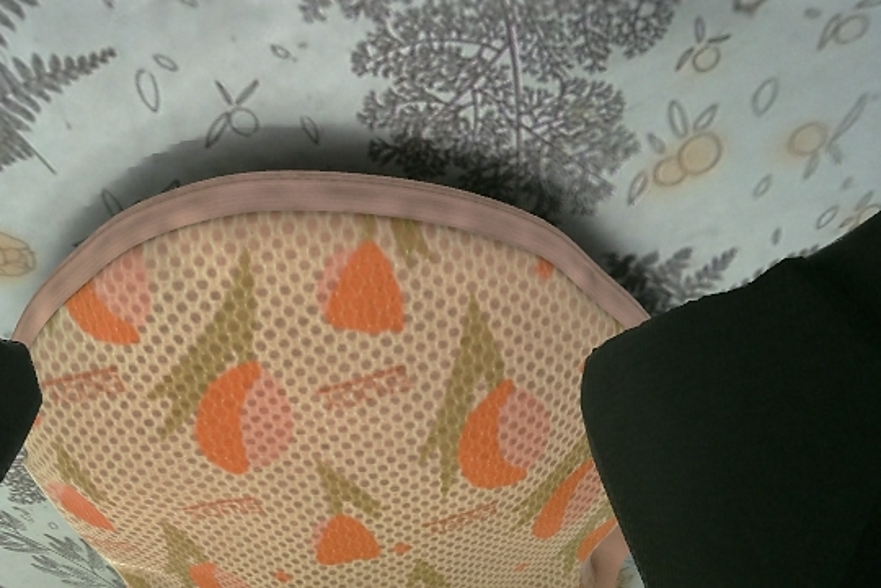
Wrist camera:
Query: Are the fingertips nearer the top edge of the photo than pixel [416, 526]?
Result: Yes.
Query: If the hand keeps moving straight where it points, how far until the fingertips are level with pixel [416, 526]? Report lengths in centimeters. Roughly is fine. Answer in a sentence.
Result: Moving straight along its axis, the tool tip reaches the level of pixel [416, 526] after 5 centimeters.
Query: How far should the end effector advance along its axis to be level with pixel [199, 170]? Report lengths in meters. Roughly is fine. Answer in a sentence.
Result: The axial distance from the jaws to pixel [199, 170] is 0.07 meters.
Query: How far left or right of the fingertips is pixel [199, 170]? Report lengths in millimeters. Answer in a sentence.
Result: In the left-right direction, pixel [199, 170] is displaced from the claw by 33 millimeters to the left.
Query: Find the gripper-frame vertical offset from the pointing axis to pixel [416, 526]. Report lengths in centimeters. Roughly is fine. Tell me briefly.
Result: Shift 10 centimeters down.
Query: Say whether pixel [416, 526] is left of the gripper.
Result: no
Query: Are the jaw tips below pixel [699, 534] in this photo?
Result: No.
